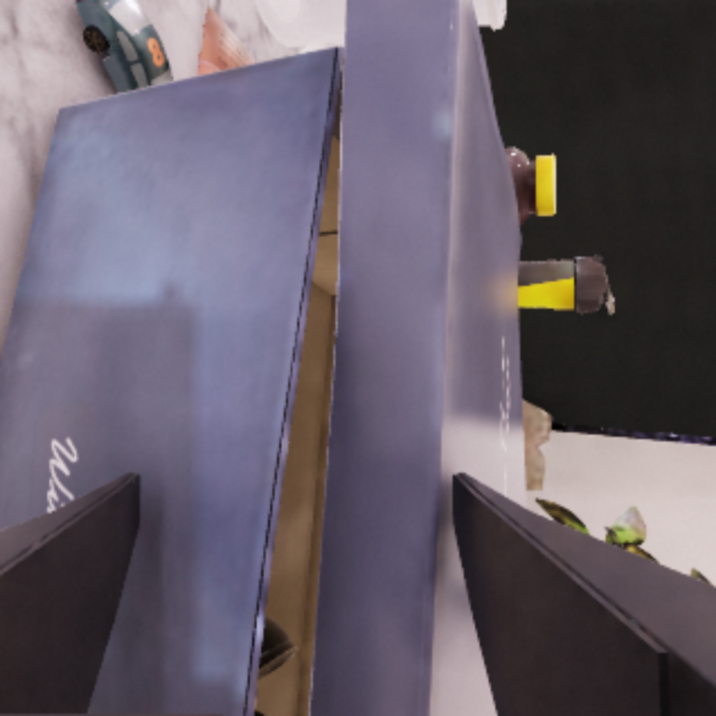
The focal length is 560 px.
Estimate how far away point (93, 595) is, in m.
0.10
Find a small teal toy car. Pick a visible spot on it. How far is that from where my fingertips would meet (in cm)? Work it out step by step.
Where the fingertips would meet: at (297, 500), depth: about 12.5 cm
Small teal toy car: at (127, 23), depth: about 21.8 cm
Forward = object depth - fingertip depth = 21.8 - 12.5 = 9.3 cm
Right of the fingertips: about -6.9 cm
Down from the fingertips: about -15.3 cm
Distance = sqrt(forward^2 + right^2 + down^2) = sqrt(9.3^2 + (-6.9)^2 + (-15.3)^2) = 19.2 cm
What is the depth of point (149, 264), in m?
0.16
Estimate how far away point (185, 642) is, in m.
0.12
